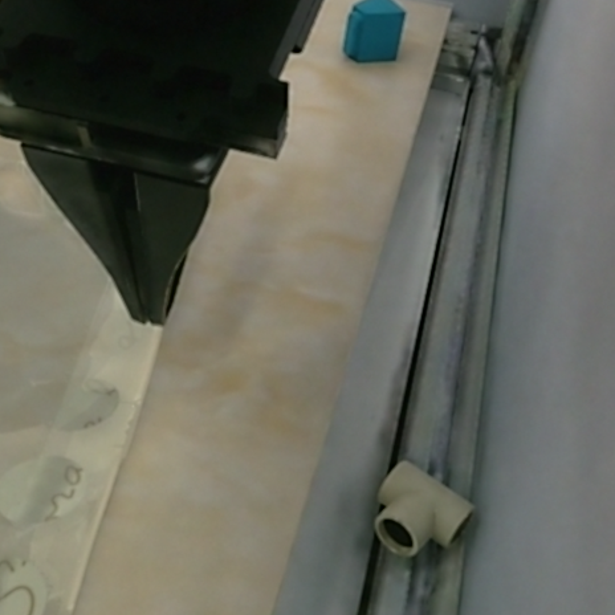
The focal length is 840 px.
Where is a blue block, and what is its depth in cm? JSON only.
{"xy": [378, 13], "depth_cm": 51.9}
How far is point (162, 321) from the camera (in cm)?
27.9
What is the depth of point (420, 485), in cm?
32.3
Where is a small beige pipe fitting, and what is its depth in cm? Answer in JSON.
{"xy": [410, 499], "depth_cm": 31.8}
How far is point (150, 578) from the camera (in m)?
0.255
